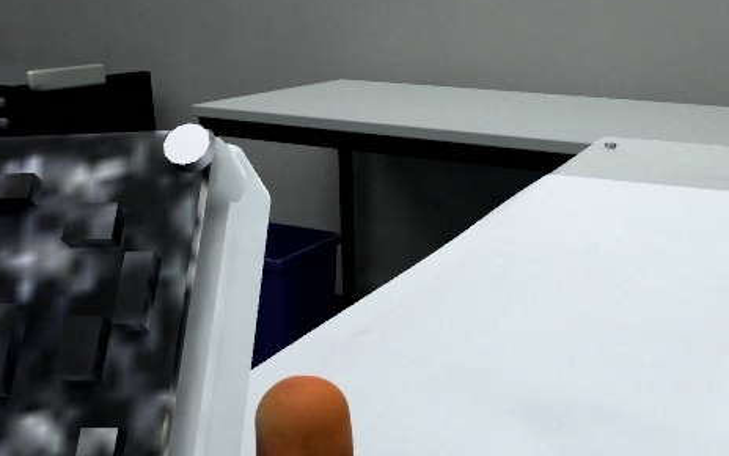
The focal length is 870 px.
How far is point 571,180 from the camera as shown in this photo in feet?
1.59

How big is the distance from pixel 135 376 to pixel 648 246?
33.4 centimetres

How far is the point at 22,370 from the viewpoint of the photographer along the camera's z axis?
0.06 meters

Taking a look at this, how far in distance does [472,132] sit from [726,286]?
135.4 centimetres

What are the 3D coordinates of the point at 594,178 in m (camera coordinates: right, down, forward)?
(0.131, -0.028, 0.489)

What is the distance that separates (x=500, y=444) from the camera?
0.686 feet

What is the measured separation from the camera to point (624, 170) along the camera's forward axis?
50.9 cm

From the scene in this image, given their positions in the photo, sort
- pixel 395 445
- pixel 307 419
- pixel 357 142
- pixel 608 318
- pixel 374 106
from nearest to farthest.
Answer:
1. pixel 307 419
2. pixel 395 445
3. pixel 608 318
4. pixel 357 142
5. pixel 374 106

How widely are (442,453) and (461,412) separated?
21 mm

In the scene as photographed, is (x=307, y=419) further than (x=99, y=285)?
Yes

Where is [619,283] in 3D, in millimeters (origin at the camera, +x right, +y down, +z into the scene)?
(95, 21, 318)

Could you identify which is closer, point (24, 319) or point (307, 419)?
point (24, 319)

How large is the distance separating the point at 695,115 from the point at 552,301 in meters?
1.68

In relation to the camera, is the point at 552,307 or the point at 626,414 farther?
the point at 552,307

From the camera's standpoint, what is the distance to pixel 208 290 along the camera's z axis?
0.211 feet

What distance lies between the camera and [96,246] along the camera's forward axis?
63 mm

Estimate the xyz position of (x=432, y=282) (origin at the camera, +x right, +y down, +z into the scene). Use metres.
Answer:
(0.026, 0.020, 0.325)

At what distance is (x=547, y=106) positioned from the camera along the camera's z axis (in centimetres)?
197.1

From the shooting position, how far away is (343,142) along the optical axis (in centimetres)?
182.4

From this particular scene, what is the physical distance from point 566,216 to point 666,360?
0.17m

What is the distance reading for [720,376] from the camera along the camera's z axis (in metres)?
0.24

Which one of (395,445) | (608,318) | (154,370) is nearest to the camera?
(154,370)

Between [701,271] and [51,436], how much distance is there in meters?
0.31
